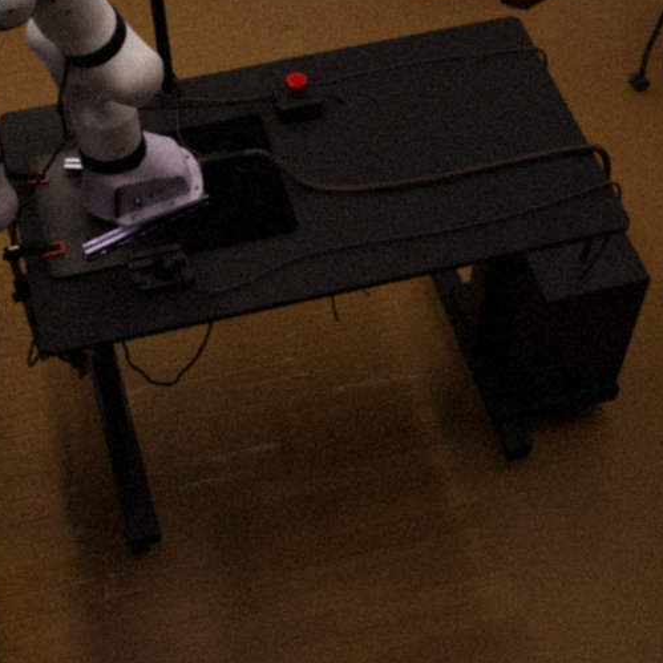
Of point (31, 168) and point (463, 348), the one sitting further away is point (463, 348).
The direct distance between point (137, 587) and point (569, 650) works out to 0.9 m.
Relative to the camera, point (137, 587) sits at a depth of 2.9 m.
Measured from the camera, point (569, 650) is 2.8 m away.
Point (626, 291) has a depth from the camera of 2.8 m.
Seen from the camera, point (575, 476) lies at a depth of 3.1 m.
